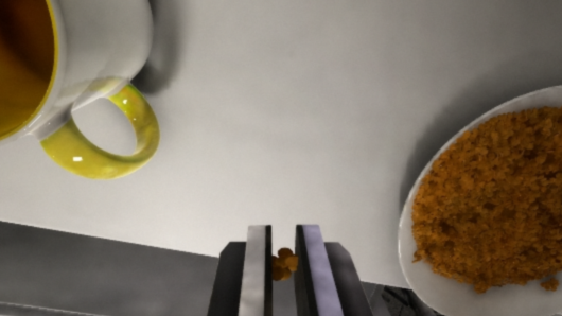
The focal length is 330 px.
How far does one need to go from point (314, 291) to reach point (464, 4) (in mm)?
194

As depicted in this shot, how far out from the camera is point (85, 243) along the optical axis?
440mm

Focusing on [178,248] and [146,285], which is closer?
[178,248]

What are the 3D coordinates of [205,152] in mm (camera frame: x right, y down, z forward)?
(-50, -4, 211)

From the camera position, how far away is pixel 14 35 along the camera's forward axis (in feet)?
0.549

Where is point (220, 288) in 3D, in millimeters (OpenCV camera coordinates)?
(-14, 29, 74)

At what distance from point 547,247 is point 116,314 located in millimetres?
408

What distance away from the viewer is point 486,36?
7.77 inches

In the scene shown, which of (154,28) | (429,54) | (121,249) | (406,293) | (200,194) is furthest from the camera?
(406,293)

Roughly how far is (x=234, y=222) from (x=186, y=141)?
0.069 meters

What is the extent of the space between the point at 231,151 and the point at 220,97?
3.6 centimetres

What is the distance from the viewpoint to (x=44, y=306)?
0.343 metres

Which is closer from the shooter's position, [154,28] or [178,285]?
[154,28]

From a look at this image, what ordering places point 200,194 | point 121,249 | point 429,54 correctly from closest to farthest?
point 429,54 < point 200,194 < point 121,249

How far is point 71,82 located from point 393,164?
19.3cm

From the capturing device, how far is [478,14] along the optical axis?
0.192m

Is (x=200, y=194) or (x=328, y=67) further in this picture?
(x=200, y=194)

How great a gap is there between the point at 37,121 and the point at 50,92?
11mm

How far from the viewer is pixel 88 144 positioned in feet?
0.380

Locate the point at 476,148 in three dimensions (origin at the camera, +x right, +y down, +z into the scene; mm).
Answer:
(116, -6, 200)

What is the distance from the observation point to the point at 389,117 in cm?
21.2

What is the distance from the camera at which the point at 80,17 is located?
0.327 ft

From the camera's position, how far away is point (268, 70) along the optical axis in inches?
7.62
